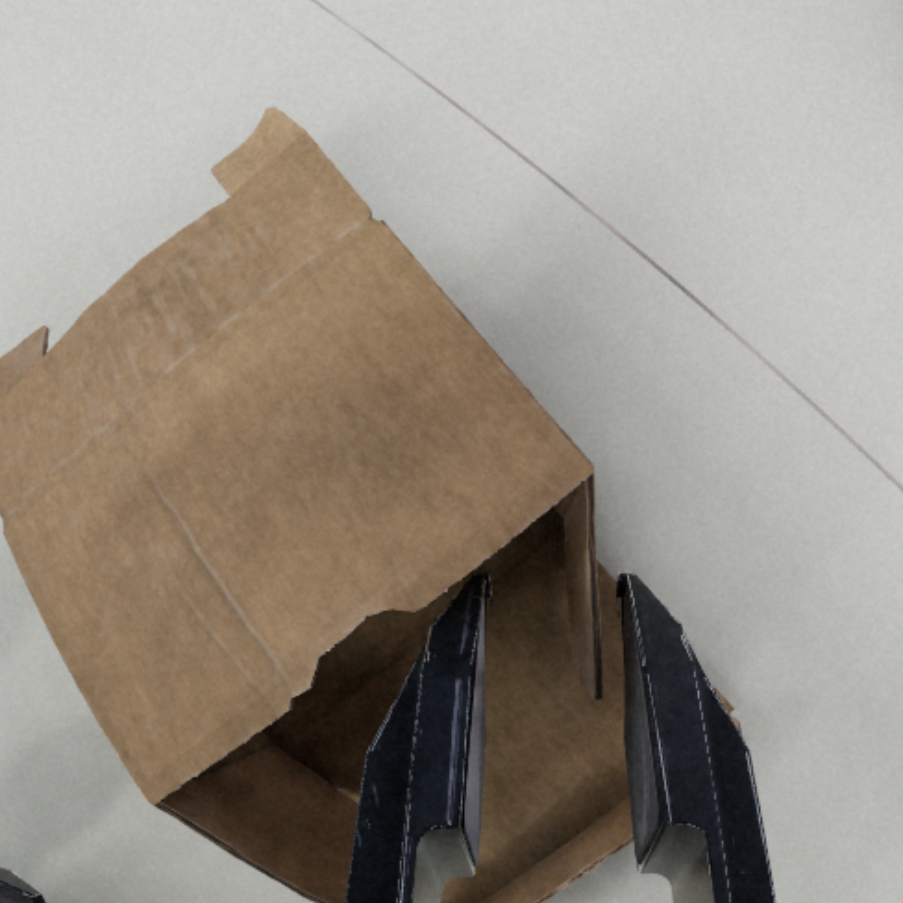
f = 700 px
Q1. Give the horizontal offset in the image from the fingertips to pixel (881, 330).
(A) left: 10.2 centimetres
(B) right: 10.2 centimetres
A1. B

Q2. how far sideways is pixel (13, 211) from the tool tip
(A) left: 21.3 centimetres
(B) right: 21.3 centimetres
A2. A

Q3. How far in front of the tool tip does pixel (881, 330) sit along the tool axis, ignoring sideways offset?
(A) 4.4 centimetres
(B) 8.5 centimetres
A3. B

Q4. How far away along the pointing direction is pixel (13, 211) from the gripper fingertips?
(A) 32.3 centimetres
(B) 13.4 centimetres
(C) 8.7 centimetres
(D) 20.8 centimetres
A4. B

